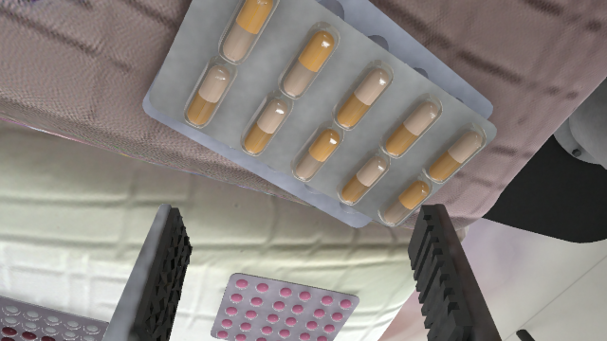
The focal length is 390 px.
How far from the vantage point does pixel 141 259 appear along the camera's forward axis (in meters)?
0.11

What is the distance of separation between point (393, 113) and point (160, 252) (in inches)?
3.23

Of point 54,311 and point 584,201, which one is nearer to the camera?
point 54,311

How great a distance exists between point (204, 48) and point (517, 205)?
0.62 meters

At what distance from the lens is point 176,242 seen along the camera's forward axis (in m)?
0.12

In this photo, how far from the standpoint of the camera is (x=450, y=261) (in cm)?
10.6

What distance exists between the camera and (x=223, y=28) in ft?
0.36

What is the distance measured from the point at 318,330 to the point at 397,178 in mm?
123

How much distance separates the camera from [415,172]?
142 mm

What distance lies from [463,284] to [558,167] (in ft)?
1.88

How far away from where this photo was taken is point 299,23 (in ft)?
0.36

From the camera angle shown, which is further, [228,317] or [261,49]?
[228,317]

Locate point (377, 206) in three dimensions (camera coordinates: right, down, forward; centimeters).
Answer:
(2.8, 1.4, 15.1)

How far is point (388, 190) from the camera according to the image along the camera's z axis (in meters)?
0.15

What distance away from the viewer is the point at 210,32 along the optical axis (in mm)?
111

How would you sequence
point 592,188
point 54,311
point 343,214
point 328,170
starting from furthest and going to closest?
point 592,188, point 54,311, point 343,214, point 328,170

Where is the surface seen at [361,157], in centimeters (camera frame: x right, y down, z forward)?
(2.0, -0.4, 13.7)

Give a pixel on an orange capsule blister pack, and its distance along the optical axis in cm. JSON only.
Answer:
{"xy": [338, 111], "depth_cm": 12.2}
